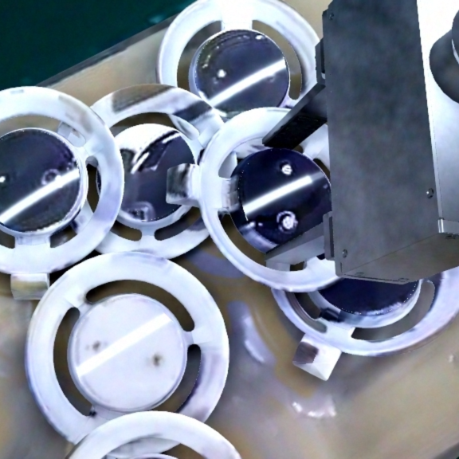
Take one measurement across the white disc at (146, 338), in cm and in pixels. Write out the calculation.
Actual span ~ 13.6 cm
Endpoints: (24, 360), (225, 325)
Span in the image = sqrt((225 - 24)**2 + (360 - 325)**2) = 204 px
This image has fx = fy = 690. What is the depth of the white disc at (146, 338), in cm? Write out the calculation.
Distance from the camera = focal length * actual span / span in the image = 690 * 13.6 / 204 = 46.0 cm
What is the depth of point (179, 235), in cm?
50.8
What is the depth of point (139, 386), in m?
0.457
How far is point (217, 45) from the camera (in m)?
0.546
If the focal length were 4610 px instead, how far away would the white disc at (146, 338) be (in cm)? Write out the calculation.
Distance from the camera = focal length * actual span / span in the image = 4610 * 13.6 / 204 = 307.3 cm
